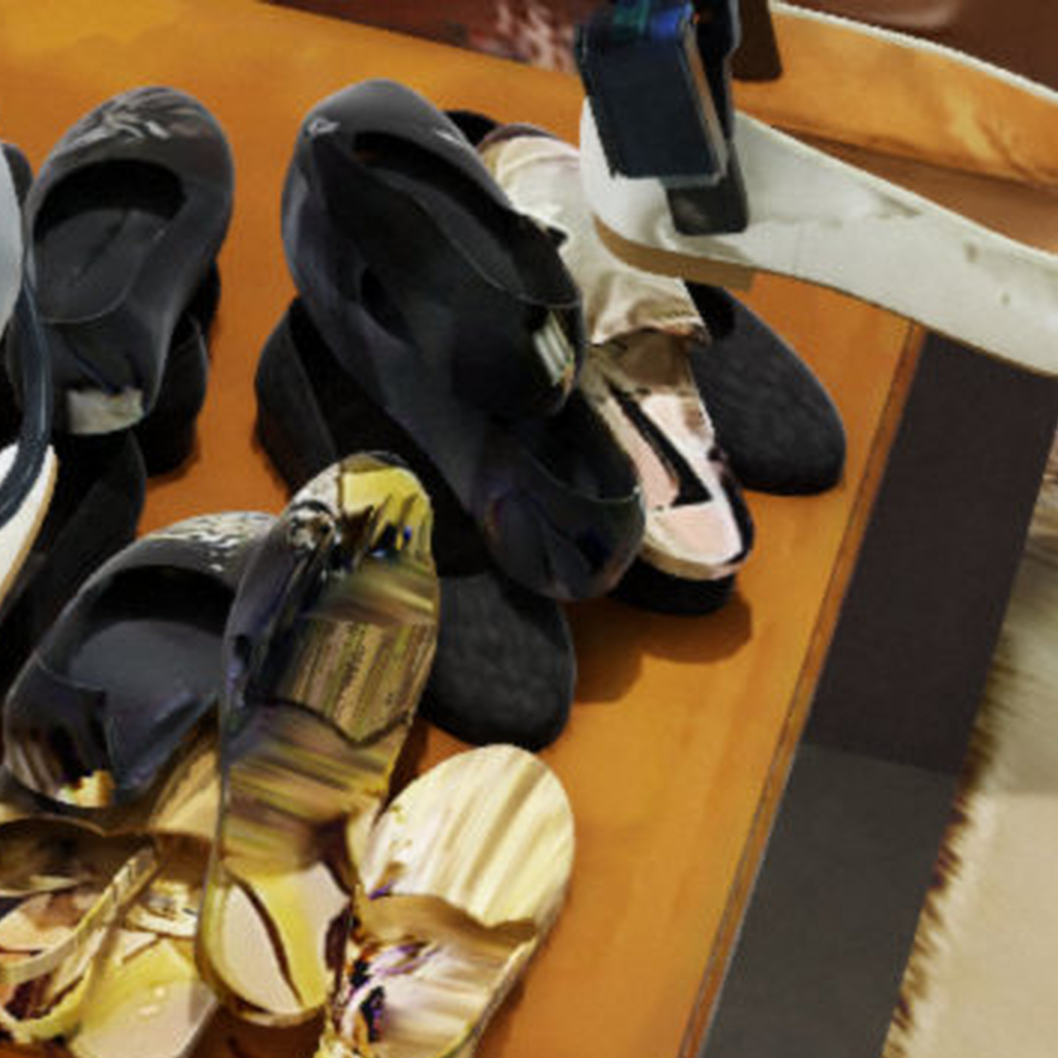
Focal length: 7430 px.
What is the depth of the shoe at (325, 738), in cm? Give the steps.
Real span ≈ 7.4 cm
Edges: (218, 707), (394, 759)
Apparent span = √((394 − 218)² + (759 − 707)²) = 184 px
Distance = focal length × real span ÷ apparent span = 7430 × 7.4 ÷ 184 = 298.8 cm
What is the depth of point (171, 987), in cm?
278.5
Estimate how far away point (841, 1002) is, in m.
3.999
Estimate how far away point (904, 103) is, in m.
2.165
